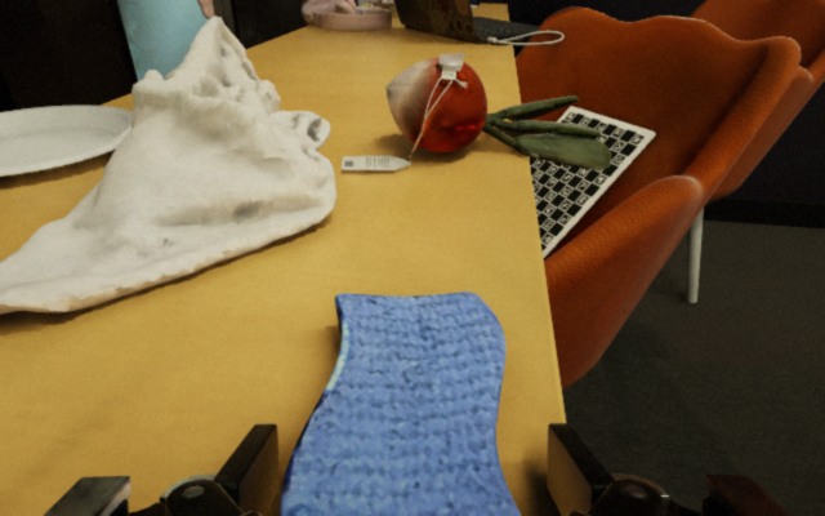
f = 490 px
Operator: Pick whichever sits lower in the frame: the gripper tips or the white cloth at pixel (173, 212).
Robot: The gripper tips
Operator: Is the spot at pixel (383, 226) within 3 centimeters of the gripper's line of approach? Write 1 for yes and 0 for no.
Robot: 0
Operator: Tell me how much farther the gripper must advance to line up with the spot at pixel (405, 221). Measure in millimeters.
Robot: Approximately 148 millimeters
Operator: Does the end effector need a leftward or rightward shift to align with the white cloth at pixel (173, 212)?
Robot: Left
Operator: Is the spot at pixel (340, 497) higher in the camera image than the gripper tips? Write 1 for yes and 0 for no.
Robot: 0
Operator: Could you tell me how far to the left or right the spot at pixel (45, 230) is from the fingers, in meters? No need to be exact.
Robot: 0.21 meters left
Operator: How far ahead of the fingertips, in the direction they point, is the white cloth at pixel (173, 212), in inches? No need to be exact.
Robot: Approximately 4 inches
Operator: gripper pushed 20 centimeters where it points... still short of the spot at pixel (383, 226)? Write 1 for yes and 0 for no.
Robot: 0
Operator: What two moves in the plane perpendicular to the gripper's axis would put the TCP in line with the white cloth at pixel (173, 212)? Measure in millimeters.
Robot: 130 millimeters left; 77 millimeters up
